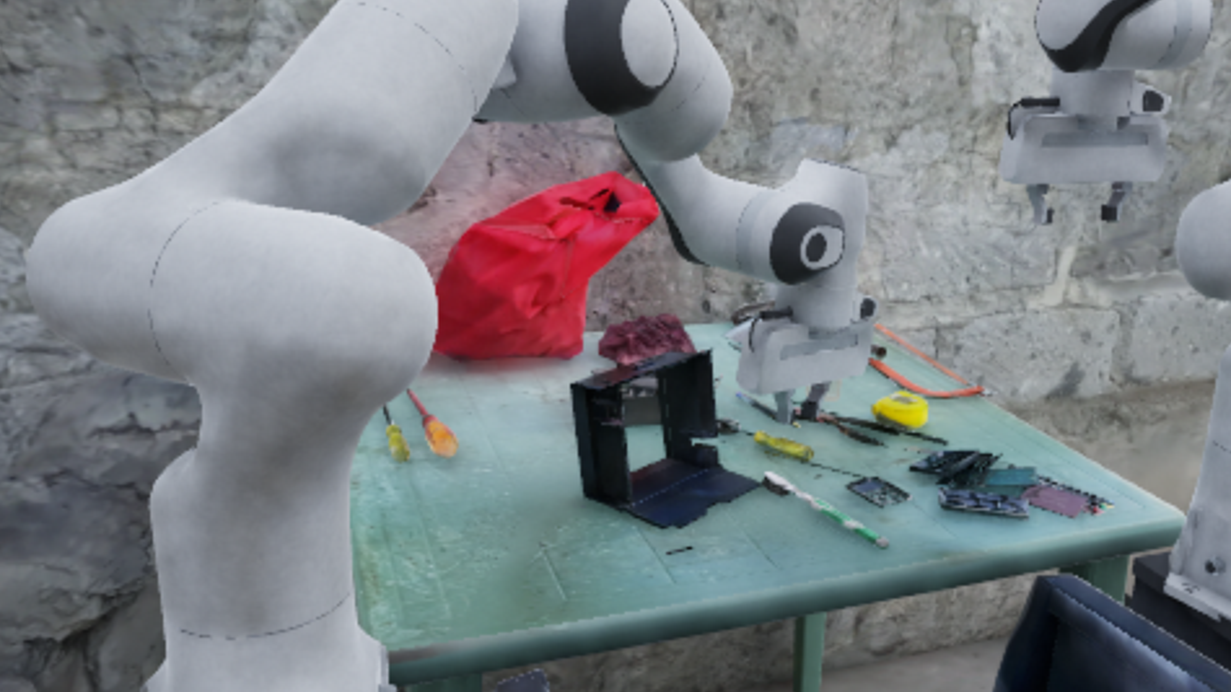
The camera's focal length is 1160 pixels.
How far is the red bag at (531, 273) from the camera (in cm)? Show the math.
Real size ≈ 28.9 cm
Edge pixels: (482, 360), (585, 179)
Size in pixels = √((585 - 482)² + (360 - 179)²) = 208 px
Distance = focal length · real size / size in pixels = 1160 · 28.9 / 208 = 161.2 cm
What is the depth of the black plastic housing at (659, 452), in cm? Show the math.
Real size ≈ 18.8 cm
Edge pixels: (630, 362), (684, 525)
Size in pixels = √((684 - 630)² + (525 - 362)²) = 172 px
Distance = focal length · real size / size in pixels = 1160 · 18.8 / 172 = 126.8 cm
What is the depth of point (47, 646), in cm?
163.9
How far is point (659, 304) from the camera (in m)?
1.88
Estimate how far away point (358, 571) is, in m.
1.06
